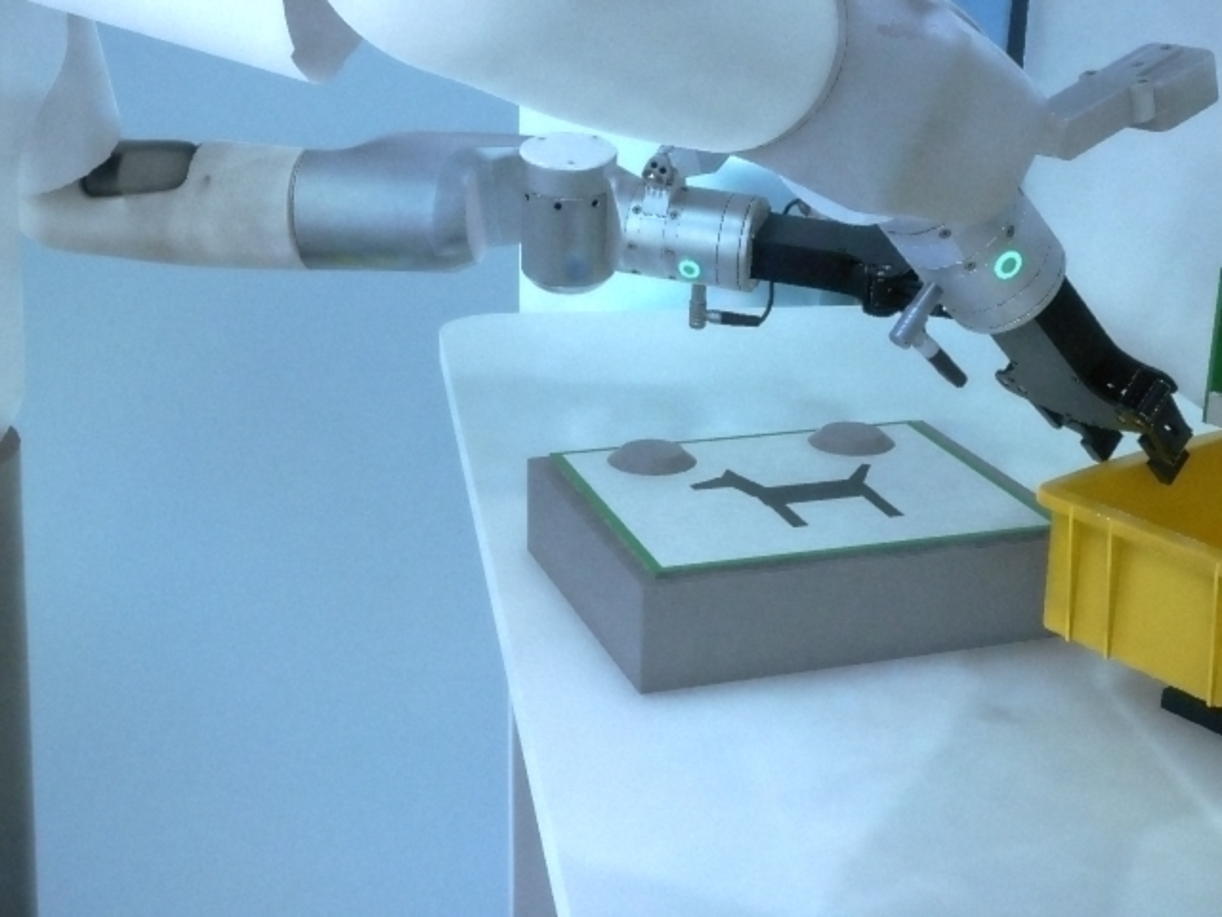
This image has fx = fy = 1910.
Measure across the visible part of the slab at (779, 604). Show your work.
Actual size ≈ 25.4 cm
Endpoints: (542, 567), (1019, 642)
Size in the image = sqrt((1019 - 542)^2 + (642 - 567)^2) = 483 px
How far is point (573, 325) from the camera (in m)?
1.539
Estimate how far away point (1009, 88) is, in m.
0.696
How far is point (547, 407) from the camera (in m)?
1.334
